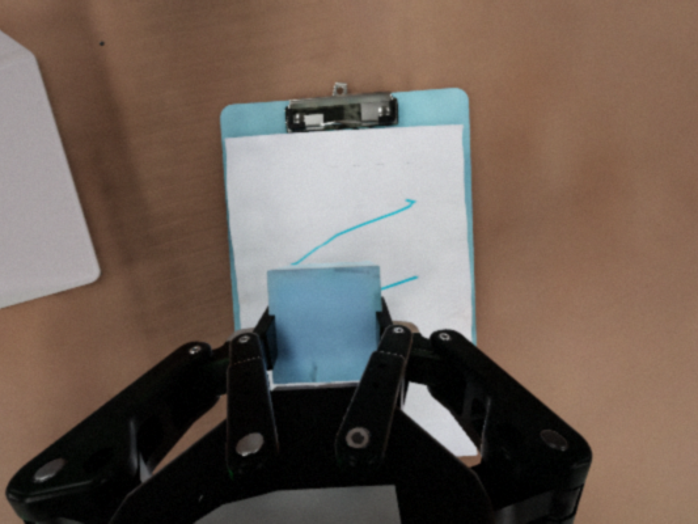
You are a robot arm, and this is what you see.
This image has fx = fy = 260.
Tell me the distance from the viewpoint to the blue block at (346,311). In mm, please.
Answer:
Somewhere near 138 mm.
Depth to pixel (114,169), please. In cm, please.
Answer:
Estimated at 25.0 cm.
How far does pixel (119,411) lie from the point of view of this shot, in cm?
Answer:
The depth is 7.9 cm.
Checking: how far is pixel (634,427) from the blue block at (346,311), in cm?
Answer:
Best guess: 31.3 cm.
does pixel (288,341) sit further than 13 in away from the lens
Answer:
No
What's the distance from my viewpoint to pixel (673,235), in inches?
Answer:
Maybe 9.3 in.
